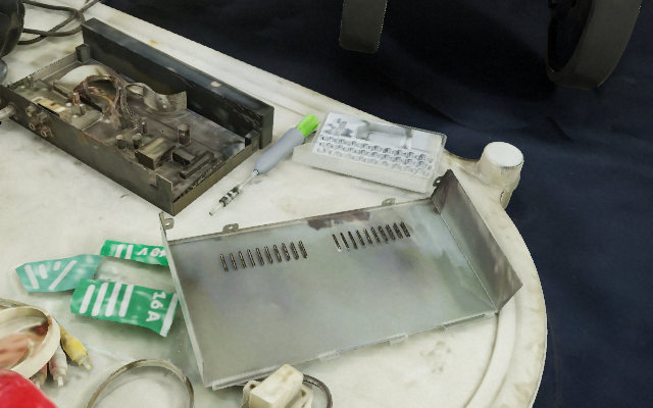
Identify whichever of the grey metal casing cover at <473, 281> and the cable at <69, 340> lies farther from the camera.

The grey metal casing cover.

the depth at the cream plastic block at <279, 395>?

42.9 centimetres.

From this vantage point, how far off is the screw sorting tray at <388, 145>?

66.0 centimetres.

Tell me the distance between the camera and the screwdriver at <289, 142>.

65.7 centimetres.

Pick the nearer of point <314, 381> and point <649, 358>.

Point <314, 381>.

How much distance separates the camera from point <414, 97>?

81.3 centimetres.

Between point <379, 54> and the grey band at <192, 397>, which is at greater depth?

Point <379, 54>.

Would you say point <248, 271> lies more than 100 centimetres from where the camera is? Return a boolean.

False

